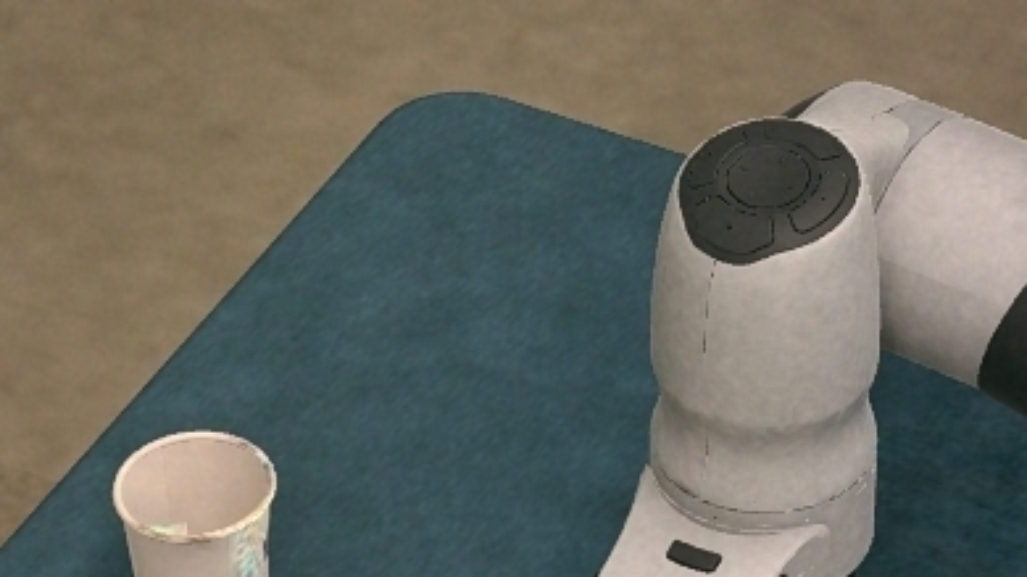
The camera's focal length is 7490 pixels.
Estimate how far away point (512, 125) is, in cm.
351.7
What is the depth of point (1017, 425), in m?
3.336
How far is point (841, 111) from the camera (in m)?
2.892
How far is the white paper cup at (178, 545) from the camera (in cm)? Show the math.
Physical size ≈ 6.0 cm
Edge pixels: (129, 545), (268, 545)
Size in pixels = 268 − 129 = 139 px
Distance = focal length × physical size / size in pixels = 7490 × 6.0 / 139 = 323.3 cm
